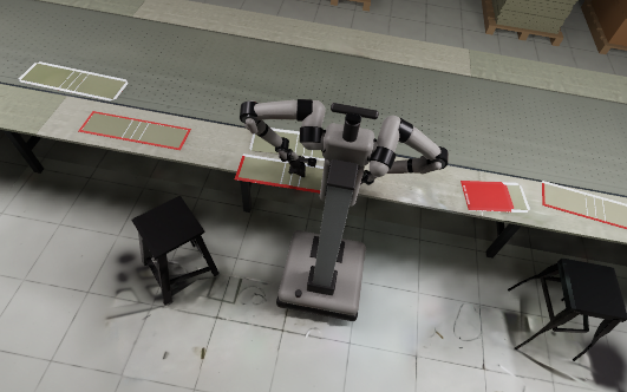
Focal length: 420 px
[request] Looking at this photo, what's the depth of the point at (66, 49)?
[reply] I'd estimate 261cm.
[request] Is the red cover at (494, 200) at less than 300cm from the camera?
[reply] Yes
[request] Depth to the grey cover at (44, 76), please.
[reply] It's about 245cm away.
